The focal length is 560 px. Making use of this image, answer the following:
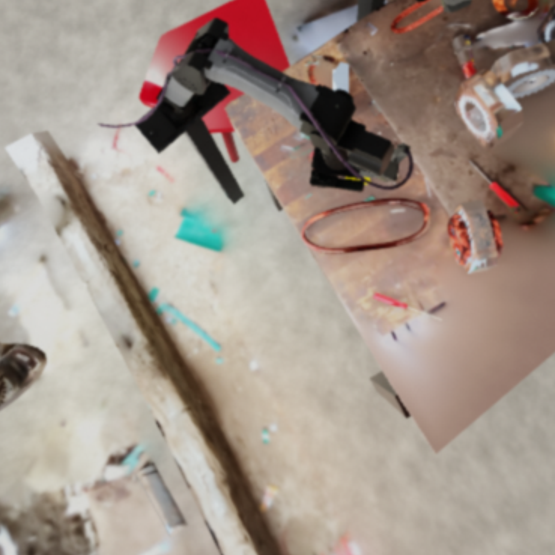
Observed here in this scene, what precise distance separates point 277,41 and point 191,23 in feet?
0.93

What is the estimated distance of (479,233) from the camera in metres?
1.09

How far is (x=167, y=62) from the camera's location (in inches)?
66.47

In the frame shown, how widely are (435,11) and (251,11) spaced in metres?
0.65

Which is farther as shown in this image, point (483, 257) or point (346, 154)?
point (483, 257)

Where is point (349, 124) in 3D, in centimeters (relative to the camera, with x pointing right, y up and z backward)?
(11.9, 25.4, -90.8)

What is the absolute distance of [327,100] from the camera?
85.5cm

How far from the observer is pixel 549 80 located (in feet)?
3.81

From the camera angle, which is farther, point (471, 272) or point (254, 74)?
point (471, 272)

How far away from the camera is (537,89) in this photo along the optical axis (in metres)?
1.20

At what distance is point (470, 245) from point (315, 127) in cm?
44.1

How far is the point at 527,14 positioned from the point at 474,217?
0.53 meters

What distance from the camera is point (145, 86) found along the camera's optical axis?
66.33 inches

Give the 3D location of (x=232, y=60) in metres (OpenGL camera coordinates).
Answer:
(-0.071, 0.340, -0.848)

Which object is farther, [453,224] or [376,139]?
[453,224]

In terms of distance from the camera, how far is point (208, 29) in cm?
84.9

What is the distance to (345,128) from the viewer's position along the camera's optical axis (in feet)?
2.88
